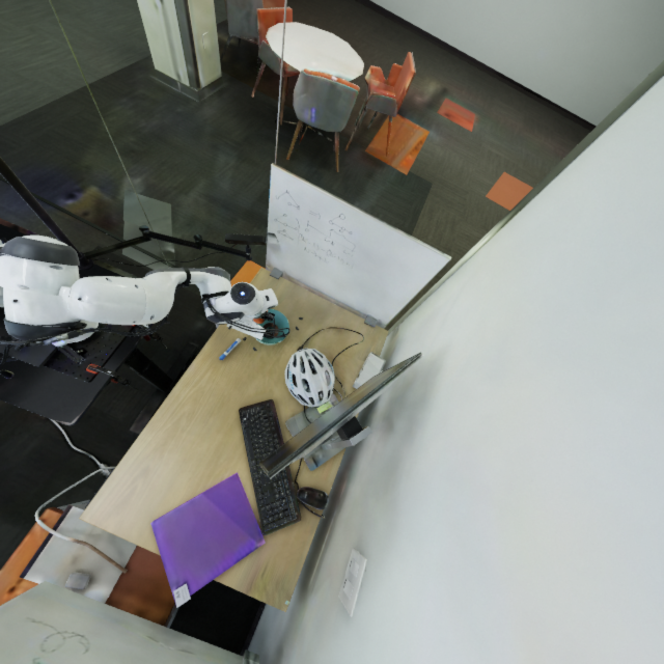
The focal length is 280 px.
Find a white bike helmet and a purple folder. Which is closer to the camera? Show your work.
White bike helmet: at (315, 377), depth ≈ 111.6 cm
Purple folder: at (218, 522), depth ≈ 94.7 cm
Depths: 94.7 < 111.6
Answer: purple folder
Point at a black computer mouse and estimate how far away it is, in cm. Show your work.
Pixel: (303, 493)
Edge pixels: (297, 492), (327, 502)
Apparent size = sqrt((327 - 297)^2 + (502 - 492)^2) = 32 px
Physical size ≈ 12.5 cm
Distance from the camera = focal length * physical size / apparent size = 280 * 12.5 / 32 = 109.4 cm
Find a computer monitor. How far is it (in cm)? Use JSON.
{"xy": [315, 436], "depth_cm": 65.2}
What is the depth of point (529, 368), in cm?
52.3
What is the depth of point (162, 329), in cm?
192.8
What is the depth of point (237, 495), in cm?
99.3
